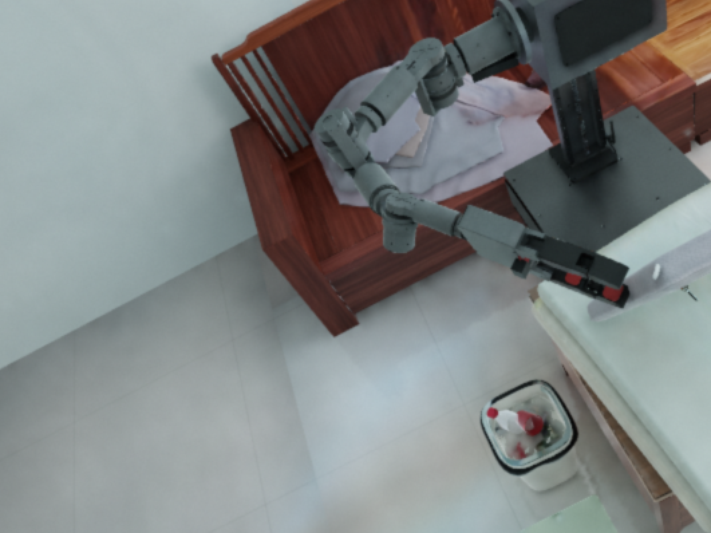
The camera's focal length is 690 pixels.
Query: quick q: point (679, 232) under 0.76 m from the cam?
Result: No.
Query: How much more remote from the camera is the waste bin seen at (541, 454) than point (655, 348)? Roughly is fine.
Result: 0.3 m.
Query: How far off is point (453, 162) from whoever took this picture? Roughly is fine.
Result: 2.6 m.
